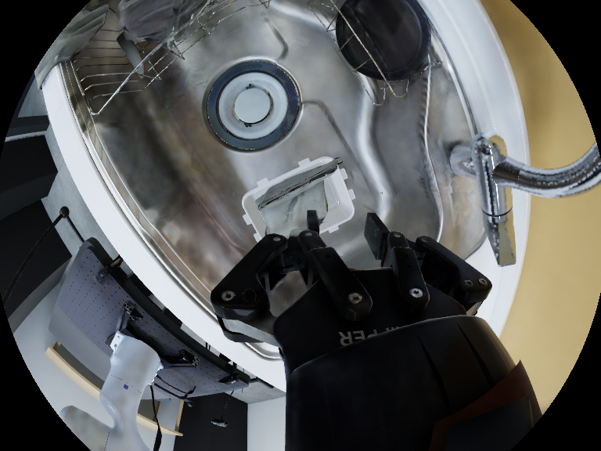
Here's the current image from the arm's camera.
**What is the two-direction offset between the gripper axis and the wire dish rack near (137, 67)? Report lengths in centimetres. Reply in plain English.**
The in-plane displacement from the gripper axis to the wire dish rack near (137, 67) amounts to 23.7 cm left and 18.0 cm up.

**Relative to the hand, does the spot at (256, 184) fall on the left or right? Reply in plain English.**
Compared with the jaws, the spot at (256, 184) is off to the left.

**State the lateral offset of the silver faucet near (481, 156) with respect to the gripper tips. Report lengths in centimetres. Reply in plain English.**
The side offset from the fingertips to the silver faucet near (481, 156) works out to 17.1 cm right.

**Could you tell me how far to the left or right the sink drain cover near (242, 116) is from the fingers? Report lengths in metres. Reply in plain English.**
The left-right offset of the sink drain cover near (242, 116) with respect to the end effector is 0.148 m left.

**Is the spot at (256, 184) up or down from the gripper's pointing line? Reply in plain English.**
For pointing at the spot at (256, 184), the required vertical shift in the gripper frame is down.

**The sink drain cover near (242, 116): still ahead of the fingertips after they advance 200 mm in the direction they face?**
yes

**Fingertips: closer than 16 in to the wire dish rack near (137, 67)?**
yes

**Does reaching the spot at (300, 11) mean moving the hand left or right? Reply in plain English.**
In the photo, the spot at (300, 11) is found to the left of the gripper.

